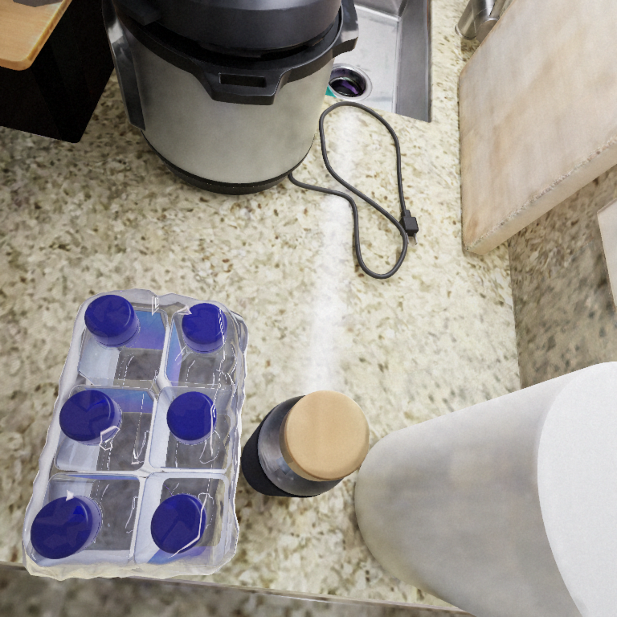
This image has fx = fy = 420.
Estimate the distance from the camera to the pressure cooker at column 180, row 85.
A: 0.41 metres
B: 0.22 metres
A
Along the camera's optical axis, how much farther is the black power cord at column 409, row 228 than point column 430, row 422?
A: 0.21 metres
B: 0.05 metres
C: 0.43 metres
D: 0.10 metres
A
depth of point column 541, row 71
A: 0.53 metres
B: 0.26 metres
C: 0.37 metres
A
please estimate depth for point column 206, row 22
A: 0.12 metres
B: 0.36 metres
C: 0.21 metres
B
What is the distance between the camera and point column 229, row 108?
A: 0.14 metres
B: 0.08 metres
C: 0.24 metres
D: 0.42 metres
D
Under 0.9 metres from the camera, point column 552, row 88?
A: Yes
B: No
A
